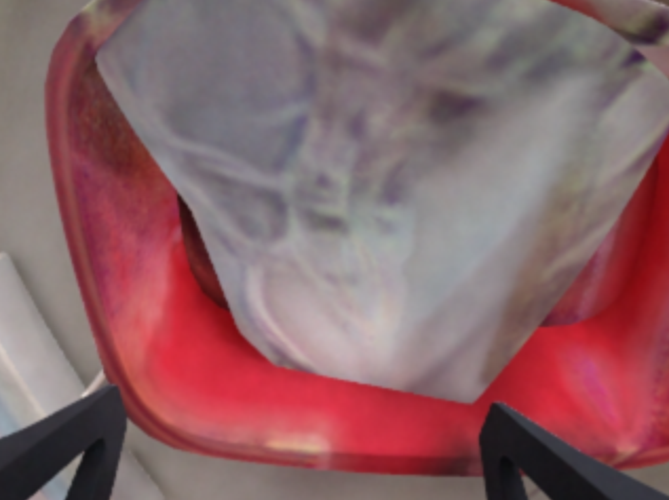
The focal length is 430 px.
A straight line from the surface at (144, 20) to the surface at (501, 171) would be eight centimetres long.
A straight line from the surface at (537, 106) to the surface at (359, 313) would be seven centimetres long.
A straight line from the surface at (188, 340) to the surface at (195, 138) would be eight centimetres long.
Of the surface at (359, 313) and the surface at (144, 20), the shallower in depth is the surface at (144, 20).
